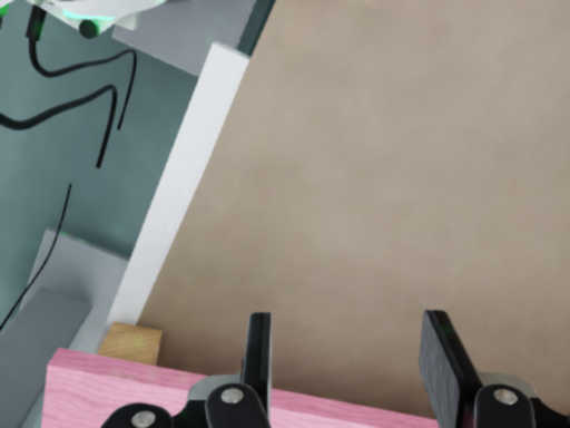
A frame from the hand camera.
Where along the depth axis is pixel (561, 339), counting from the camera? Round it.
Maybe 48 cm.

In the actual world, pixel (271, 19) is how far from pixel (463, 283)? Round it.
Roughly 25 cm in a straight line.

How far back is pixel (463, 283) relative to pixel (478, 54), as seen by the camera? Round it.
About 6 cm further away.

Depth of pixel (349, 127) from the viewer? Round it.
42 cm from the camera.

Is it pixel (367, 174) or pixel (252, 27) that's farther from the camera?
That would be pixel (252, 27).

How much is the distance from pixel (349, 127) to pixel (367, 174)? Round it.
That's roughly 4 cm.

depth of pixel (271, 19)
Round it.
It's roughly 39 cm from the lens.

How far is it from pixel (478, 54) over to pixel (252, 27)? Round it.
77 cm

